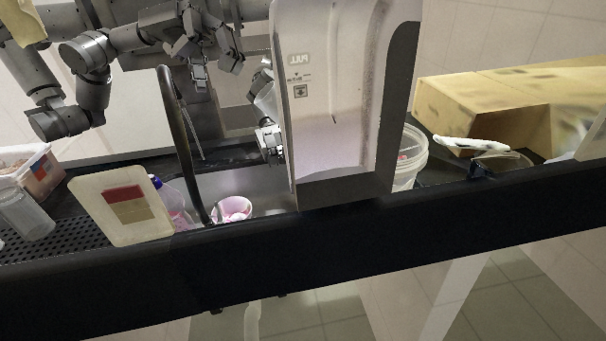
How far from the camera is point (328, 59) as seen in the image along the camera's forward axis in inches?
15.10

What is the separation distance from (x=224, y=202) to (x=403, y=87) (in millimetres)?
710

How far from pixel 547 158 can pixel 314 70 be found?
29.39 inches

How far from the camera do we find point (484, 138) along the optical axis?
750 millimetres

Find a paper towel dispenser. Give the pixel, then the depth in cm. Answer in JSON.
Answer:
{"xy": [324, 170], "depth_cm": 49.2}

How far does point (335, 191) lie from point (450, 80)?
2.315 ft

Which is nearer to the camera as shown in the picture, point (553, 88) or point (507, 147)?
point (507, 147)

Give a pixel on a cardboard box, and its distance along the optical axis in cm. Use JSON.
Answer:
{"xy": [468, 98], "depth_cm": 76.9}

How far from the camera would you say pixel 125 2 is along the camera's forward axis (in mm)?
701

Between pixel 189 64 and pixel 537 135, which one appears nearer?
pixel 189 64

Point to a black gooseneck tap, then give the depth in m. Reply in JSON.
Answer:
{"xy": [173, 103], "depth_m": 0.424}

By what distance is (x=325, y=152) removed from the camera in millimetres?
471

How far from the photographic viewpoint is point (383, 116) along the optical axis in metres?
0.390

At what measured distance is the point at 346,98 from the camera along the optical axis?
1.384 feet

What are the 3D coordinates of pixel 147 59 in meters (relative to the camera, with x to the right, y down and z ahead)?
(-0.450, -0.321, 0.788)

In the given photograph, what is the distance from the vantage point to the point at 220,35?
50.3 centimetres

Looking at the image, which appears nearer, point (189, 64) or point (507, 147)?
point (507, 147)

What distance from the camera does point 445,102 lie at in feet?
2.644

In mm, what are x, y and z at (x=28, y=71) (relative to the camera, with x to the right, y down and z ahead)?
(-684, -247, 682)

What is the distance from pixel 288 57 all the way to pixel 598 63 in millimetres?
1155
